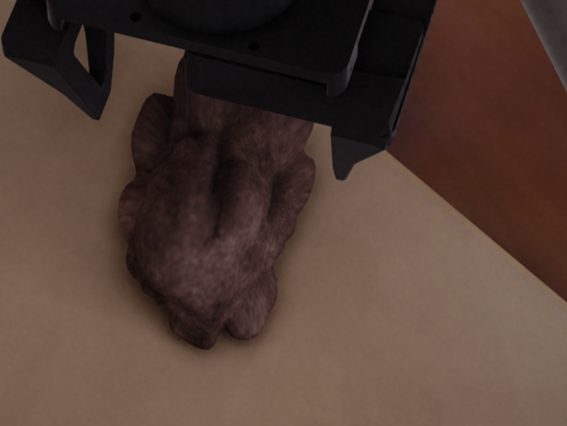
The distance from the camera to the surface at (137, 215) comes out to 916 millimetres.
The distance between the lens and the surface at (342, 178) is 905 millimetres.
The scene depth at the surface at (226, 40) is 818 millimetres.
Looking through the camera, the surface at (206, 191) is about 913 millimetres away.
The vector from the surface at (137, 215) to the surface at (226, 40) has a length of 118 millimetres.
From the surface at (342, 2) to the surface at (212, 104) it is 130 millimetres.
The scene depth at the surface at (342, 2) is 827 millimetres.
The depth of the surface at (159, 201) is 912 millimetres.
